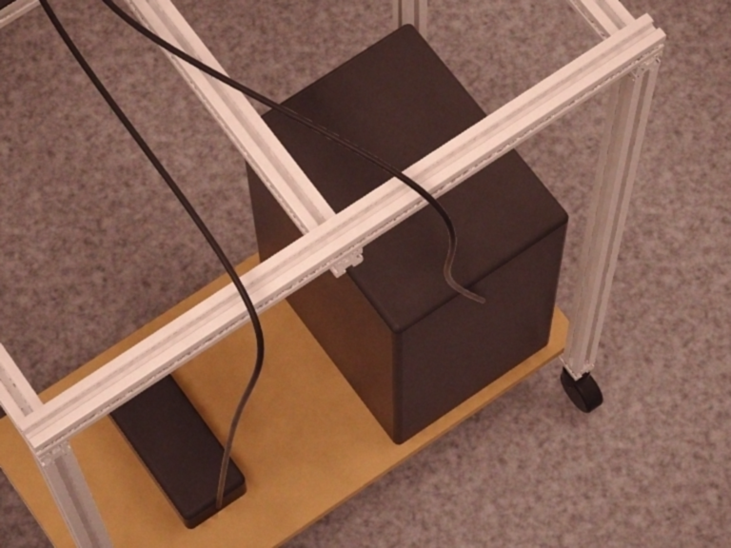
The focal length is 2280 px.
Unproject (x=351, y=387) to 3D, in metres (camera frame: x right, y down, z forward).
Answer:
(-0.012, 0.095, 1.907)

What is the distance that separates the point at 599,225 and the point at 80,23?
2.224 ft

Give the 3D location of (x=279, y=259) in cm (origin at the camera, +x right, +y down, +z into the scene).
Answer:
(-5.1, -0.9, 134.9)

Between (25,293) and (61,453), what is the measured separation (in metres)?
0.719

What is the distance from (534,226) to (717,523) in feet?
1.340

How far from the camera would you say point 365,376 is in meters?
1.824

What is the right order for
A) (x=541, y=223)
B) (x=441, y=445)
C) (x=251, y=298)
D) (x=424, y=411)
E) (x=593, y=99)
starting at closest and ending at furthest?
(x=251, y=298) → (x=541, y=223) → (x=424, y=411) → (x=441, y=445) → (x=593, y=99)

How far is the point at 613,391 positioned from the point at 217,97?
0.692 meters

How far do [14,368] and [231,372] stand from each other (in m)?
0.576

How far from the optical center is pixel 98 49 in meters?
2.135

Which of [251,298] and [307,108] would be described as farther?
[307,108]

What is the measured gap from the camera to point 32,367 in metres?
2.012

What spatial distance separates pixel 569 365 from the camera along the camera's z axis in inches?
75.89

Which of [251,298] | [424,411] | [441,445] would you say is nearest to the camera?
[251,298]

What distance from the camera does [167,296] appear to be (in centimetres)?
203.7

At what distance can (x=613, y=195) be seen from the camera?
1594 millimetres

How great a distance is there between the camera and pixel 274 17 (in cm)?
214.6

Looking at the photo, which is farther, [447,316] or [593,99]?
[593,99]

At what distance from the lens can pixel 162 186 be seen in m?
2.079

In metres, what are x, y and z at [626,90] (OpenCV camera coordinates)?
(0.167, -0.117, 1.456)

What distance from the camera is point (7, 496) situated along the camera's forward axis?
6.452ft

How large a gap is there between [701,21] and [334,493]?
0.601 metres

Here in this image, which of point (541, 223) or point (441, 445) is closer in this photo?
point (541, 223)
